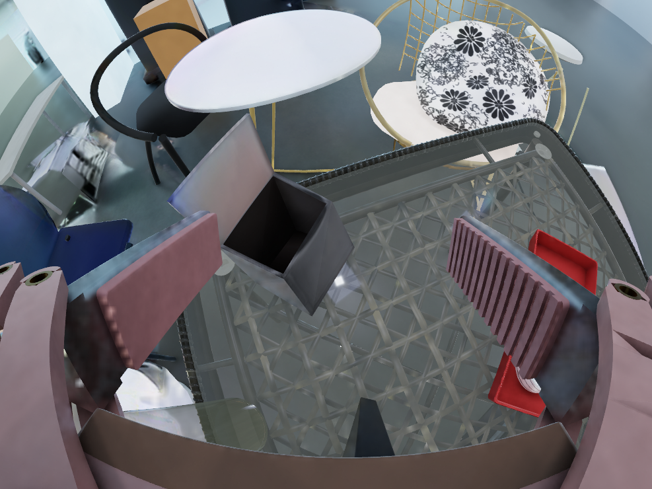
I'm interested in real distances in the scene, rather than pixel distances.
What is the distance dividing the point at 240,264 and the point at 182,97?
0.440 meters

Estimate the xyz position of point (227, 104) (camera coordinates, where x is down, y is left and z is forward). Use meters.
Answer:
(-0.238, 0.167, 0.427)

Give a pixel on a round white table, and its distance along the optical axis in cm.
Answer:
[291, 49], 49.7 cm

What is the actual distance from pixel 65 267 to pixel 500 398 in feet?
3.232

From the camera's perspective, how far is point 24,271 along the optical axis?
1.658 feet

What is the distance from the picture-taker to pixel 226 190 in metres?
0.190

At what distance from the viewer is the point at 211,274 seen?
0.295ft

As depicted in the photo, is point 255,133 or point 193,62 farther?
point 193,62

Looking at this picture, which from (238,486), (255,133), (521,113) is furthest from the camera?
(521,113)

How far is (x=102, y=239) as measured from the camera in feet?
1.965

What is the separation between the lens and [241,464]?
0.64 inches

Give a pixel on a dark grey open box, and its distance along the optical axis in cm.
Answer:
(287, 215), 28.4 cm

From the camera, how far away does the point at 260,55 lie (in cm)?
50.1

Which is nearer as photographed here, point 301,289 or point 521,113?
point 301,289

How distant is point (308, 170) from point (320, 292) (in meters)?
0.963

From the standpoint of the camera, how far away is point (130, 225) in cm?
61.7

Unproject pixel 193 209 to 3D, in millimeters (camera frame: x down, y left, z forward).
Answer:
(-23, 84, 169)

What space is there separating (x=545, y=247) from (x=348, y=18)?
667 millimetres

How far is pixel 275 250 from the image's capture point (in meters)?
0.296
